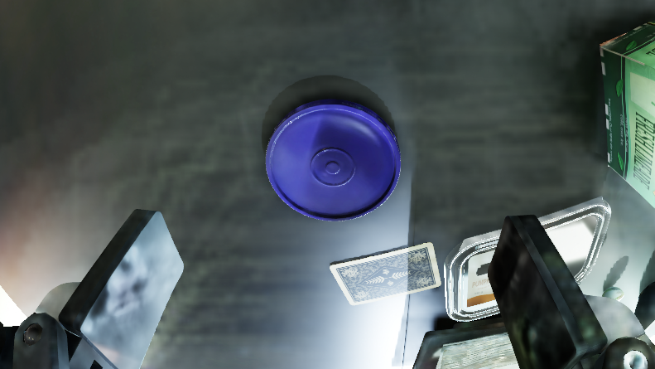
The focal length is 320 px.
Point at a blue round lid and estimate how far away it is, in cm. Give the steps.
Position in the image: (346, 141)
Endpoints: (265, 160), (400, 160)
Span in the image = 400 − 265 = 135 px
Real span ≈ 8.7 cm
Distance from the camera = focal length × real span ÷ span in the image = 320 × 8.7 ÷ 135 = 20.6 cm
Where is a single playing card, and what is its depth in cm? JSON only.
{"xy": [421, 263], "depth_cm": 25.8}
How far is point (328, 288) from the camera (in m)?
0.273
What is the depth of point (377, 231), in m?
0.242
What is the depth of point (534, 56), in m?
0.182
